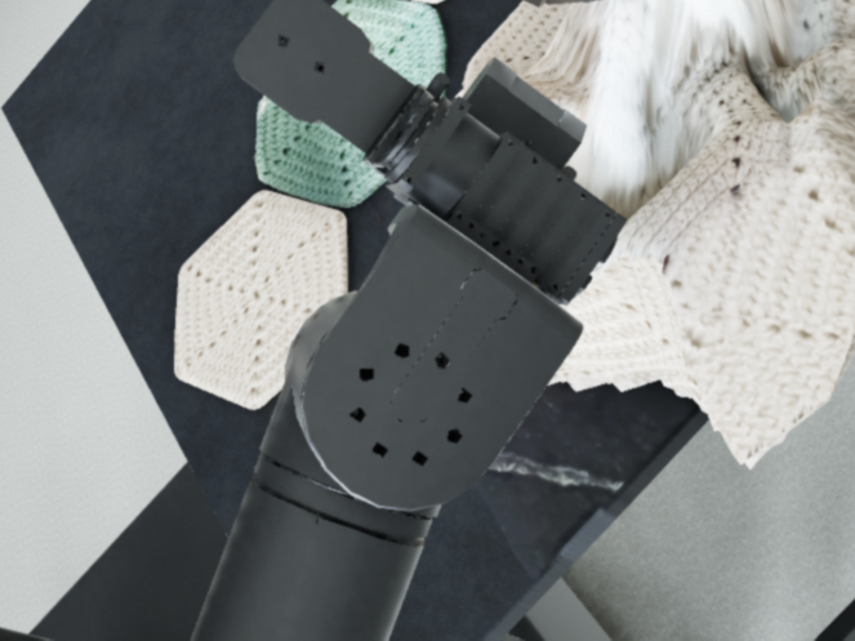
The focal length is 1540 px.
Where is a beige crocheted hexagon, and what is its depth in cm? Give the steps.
Pixel: (276, 235)
Edges: (192, 384), (316, 203)
Span in the image = sqrt((316 - 192)^2 + (384 - 203)^2) = 219 px
True span ≈ 15.7 cm
Depth = focal length * true span / span in the image = 1540 * 15.7 / 219 = 110.4 cm
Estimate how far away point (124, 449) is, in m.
2.17
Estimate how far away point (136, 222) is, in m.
1.21
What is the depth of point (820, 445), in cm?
160.4
